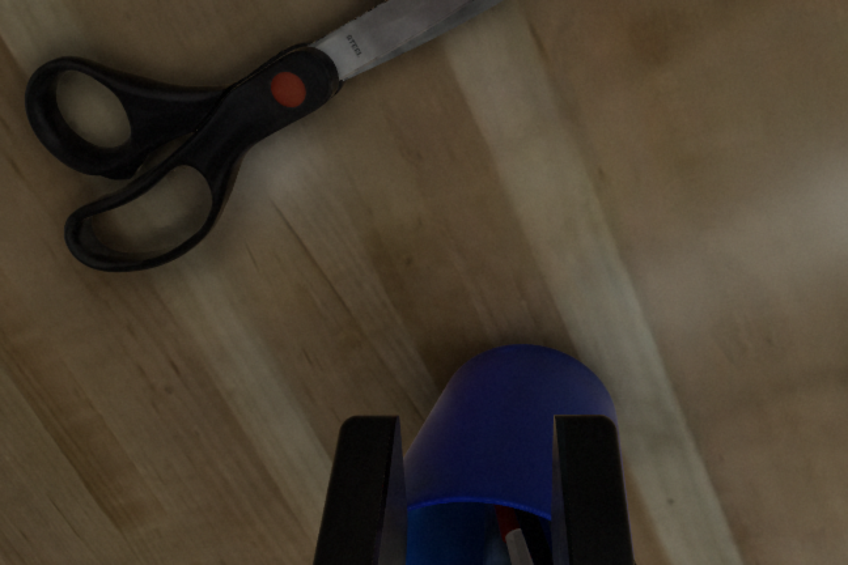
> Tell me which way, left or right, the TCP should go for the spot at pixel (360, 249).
Should be left.
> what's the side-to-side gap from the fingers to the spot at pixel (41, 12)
141 mm to the left, more or less.
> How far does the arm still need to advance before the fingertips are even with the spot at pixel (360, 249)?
About 174 mm, forward only.
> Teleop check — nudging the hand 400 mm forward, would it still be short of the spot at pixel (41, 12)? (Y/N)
N
